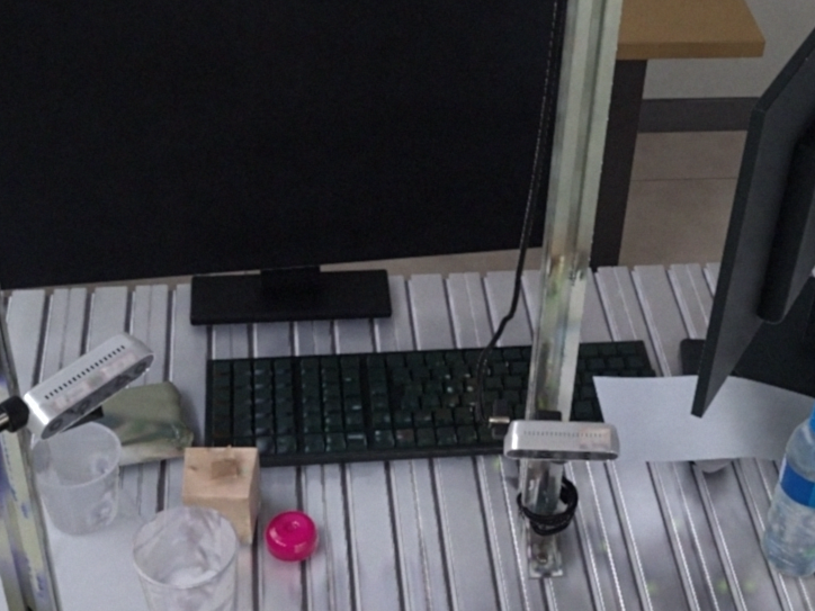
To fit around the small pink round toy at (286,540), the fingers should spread 0.04 m.
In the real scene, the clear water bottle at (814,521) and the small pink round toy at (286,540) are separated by 0.44 m, point to point.
